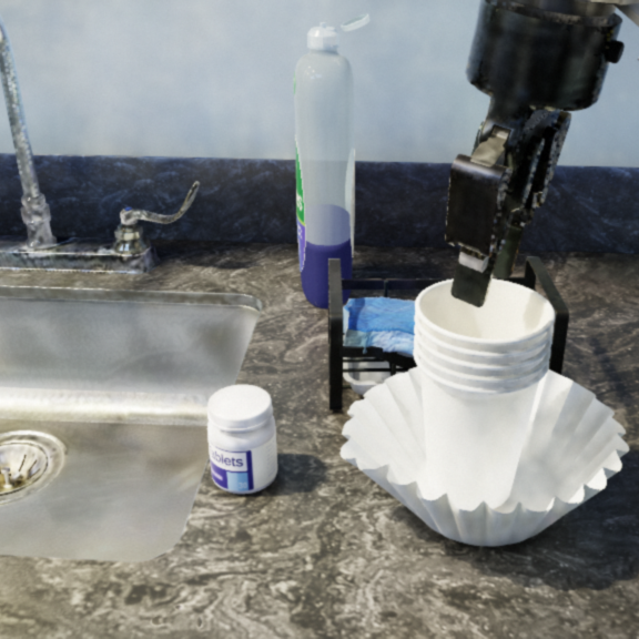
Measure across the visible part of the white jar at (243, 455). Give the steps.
True span ≈ 4.8 cm
Opposite edges: (209, 459), (277, 453)
Apparent span = √((277 - 209)² + (459 - 453)²) = 68 px
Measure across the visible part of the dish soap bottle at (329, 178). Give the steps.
True span ≈ 5.6 cm
Opposite edges: (296, 178), (354, 178)
Apparent span = 354 - 296 = 58 px
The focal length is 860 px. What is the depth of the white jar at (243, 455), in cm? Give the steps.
Distance = focal length · true span / apparent span = 860 · 4.8 / 68 = 60.7 cm
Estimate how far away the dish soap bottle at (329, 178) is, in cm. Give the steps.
Distance = focal length · true span / apparent span = 860 · 5.6 / 58 = 83.0 cm
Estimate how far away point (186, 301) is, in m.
0.905
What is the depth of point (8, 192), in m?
1.012
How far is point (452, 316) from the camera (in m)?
0.591
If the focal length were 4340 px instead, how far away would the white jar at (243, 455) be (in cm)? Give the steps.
Distance = focal length · true span / apparent span = 4340 · 4.8 / 68 = 306.4 cm
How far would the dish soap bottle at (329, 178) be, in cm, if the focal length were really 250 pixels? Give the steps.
Distance = focal length · true span / apparent span = 250 · 5.6 / 58 = 24.1 cm
